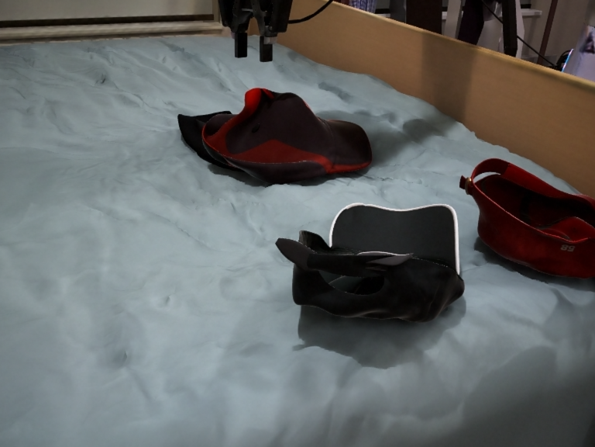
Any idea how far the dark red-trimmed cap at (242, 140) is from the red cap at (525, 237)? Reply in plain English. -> Approximately 0.460 m.
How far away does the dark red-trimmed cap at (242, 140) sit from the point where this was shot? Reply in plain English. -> It's about 0.909 m away.
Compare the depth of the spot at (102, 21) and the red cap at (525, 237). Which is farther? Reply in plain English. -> The spot at (102, 21) is further.
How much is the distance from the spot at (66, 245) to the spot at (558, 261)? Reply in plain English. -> roughly 0.572 m
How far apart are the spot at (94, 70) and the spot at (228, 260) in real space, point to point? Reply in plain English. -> roughly 0.846 m
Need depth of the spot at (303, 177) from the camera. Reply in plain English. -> Roughly 0.857 m from the viewpoint.
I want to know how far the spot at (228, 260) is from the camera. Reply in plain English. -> 0.699 m or so.
